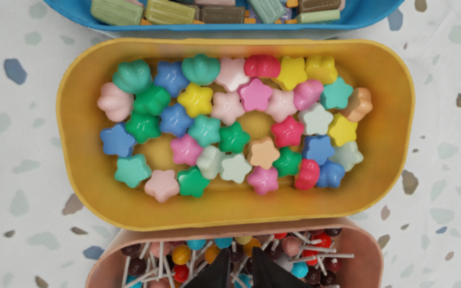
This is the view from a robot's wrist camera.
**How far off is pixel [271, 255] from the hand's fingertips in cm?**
3.3 centimetres

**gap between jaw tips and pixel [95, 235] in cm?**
11.2 centimetres

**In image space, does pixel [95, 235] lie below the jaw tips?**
no

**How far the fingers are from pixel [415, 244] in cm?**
16.9 centimetres

